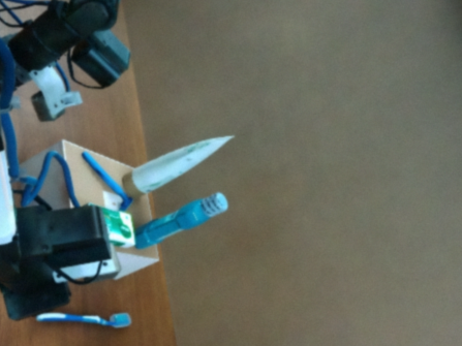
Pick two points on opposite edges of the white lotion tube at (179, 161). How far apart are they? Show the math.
Physical size ~ 19.0 cm
Edge pixels: (134, 184), (230, 136)
Size in pixels = sqrt((230 - 134)**2 + (184 - 136)**2) = 107 px
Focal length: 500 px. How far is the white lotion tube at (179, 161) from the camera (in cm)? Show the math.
Distance = focal length * physical size / size in pixels = 500 * 19.0 / 107 = 88.8 cm
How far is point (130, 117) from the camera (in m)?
1.172
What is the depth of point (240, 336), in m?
0.968
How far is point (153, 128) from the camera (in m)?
1.183
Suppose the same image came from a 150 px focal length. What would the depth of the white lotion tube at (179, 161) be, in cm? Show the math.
Distance = focal length * physical size / size in pixels = 150 * 19.0 / 107 = 26.6 cm
